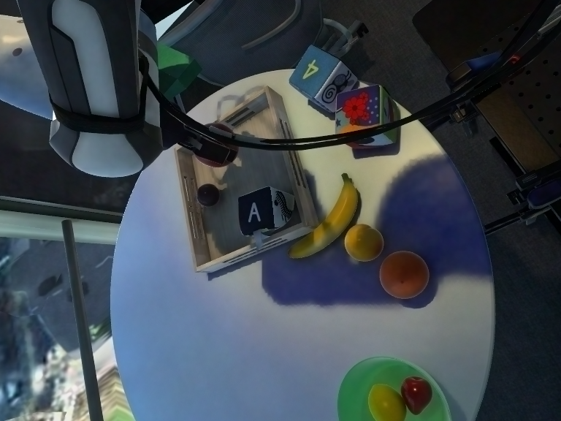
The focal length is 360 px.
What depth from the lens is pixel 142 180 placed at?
0.98m

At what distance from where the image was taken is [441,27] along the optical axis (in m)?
0.67

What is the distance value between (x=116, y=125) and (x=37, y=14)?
0.326 feet

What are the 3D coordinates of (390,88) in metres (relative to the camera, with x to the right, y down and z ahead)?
(0.534, -0.594, 1.755)

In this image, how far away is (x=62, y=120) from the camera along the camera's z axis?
11.07 inches

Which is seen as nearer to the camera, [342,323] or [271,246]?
[342,323]

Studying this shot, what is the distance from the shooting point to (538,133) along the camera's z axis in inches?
22.15

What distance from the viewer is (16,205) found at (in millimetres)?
1270

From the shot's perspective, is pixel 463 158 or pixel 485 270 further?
pixel 463 158

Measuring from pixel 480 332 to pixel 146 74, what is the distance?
1.725ft

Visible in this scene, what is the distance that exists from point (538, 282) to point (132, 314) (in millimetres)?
1391

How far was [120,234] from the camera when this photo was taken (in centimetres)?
100.1

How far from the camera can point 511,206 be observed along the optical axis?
1.41 metres

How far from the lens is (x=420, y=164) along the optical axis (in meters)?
0.58

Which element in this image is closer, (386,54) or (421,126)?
(421,126)

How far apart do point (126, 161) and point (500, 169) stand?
4.982 feet

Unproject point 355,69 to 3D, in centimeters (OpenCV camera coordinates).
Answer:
(38.8, -72.9, 187.4)
